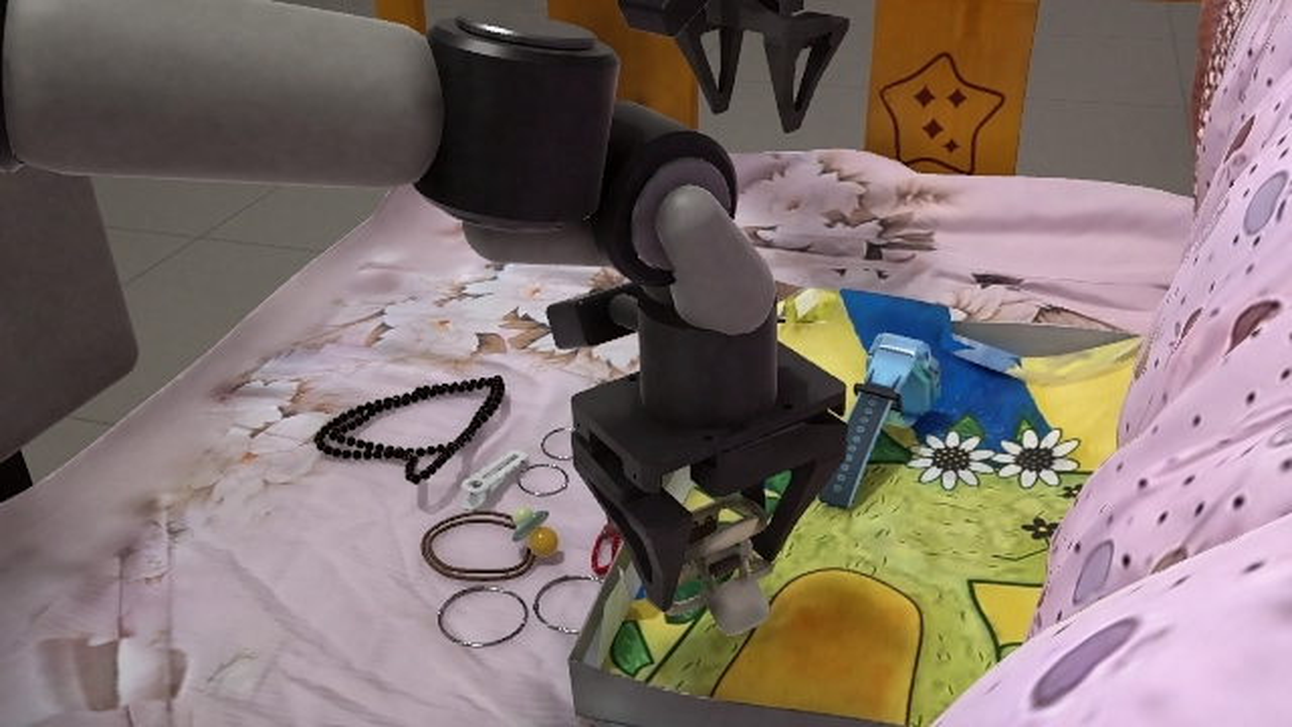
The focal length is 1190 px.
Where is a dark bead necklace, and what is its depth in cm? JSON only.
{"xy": [489, 404], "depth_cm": 76.5}
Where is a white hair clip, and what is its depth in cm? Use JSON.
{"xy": [471, 503], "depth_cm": 69.7}
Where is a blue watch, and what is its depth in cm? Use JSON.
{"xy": [893, 386], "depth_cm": 69.6}
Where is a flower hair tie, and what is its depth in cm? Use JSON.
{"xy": [546, 546], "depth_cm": 64.6}
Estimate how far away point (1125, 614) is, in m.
0.185
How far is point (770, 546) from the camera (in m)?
0.555
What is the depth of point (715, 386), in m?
0.468
